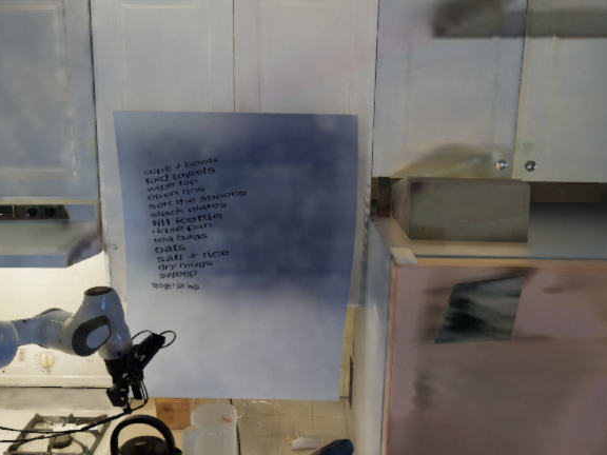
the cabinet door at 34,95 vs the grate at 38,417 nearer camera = The cabinet door.
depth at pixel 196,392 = 6.1 ft.
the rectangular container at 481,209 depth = 4.8 ft.
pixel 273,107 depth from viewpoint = 5.6 ft.
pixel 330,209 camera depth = 5.8 ft.
